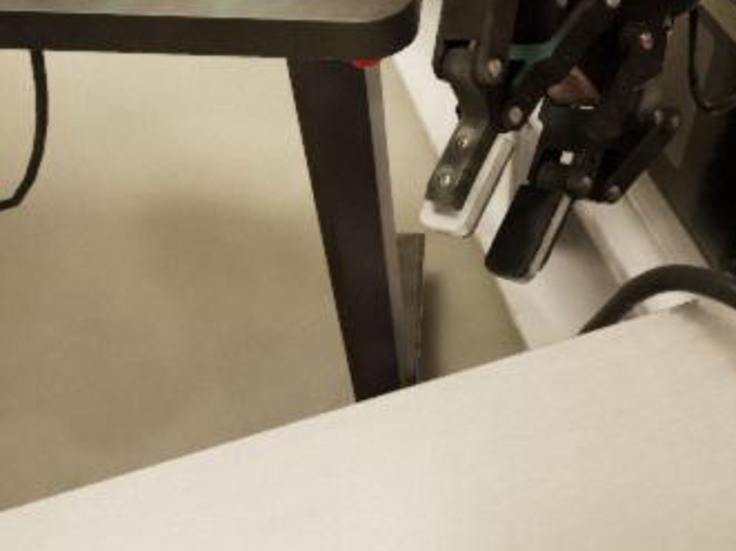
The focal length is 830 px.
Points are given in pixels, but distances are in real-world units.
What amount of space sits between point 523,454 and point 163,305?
1.258 m

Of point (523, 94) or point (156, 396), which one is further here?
point (156, 396)

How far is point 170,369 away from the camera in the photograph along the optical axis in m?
1.347

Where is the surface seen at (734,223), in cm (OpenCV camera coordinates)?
(28.8, -4.1, 61.5)

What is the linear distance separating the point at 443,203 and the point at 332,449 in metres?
0.088

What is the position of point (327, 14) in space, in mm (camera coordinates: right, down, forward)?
(-15, -100, 317)

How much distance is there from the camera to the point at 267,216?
1526 millimetres

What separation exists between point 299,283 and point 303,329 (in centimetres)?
9.6

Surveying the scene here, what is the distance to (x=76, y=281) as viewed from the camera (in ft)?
4.830

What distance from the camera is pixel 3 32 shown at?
33.9 centimetres

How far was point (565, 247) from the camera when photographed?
1.294m

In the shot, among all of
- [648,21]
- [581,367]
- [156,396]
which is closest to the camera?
[581,367]

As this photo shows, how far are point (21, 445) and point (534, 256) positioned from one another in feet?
3.827

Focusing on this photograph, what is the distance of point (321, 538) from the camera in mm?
214

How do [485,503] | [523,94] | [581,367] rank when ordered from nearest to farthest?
[485,503]
[581,367]
[523,94]

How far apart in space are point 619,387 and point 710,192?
469 mm

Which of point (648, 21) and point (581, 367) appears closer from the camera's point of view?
point (581, 367)

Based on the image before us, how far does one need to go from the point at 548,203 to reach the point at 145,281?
48.80 inches

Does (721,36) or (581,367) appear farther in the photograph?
(721,36)

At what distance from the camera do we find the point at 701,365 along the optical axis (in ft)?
0.762

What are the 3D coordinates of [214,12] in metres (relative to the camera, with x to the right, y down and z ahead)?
(-0.057, -0.100, 0.322)

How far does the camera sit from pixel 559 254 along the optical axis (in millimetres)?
1287

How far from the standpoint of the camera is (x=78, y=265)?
1.493 m
